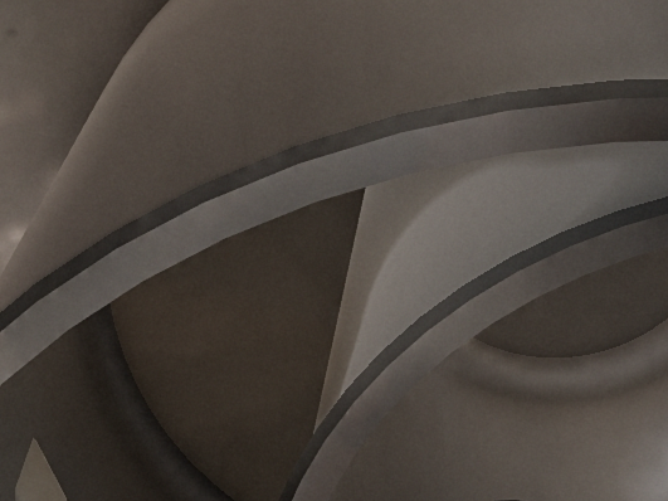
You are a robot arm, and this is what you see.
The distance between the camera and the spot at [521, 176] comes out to 4.5 inches.
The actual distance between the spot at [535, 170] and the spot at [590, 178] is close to 0.4 inches.
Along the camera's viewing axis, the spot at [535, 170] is 4.5 inches out.
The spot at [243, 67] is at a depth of 4.2 inches.
